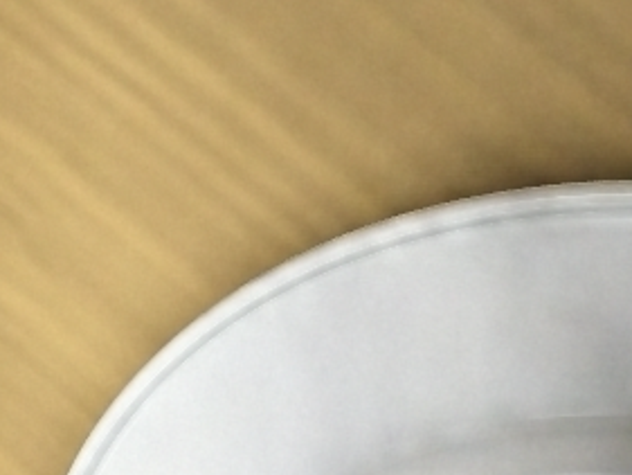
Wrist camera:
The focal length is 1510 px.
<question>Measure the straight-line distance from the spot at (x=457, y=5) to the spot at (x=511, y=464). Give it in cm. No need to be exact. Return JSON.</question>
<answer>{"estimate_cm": 5}</answer>
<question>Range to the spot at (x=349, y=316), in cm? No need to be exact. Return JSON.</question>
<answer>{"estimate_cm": 16}</answer>
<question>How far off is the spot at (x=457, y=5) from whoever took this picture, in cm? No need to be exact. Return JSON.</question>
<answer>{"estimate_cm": 15}</answer>
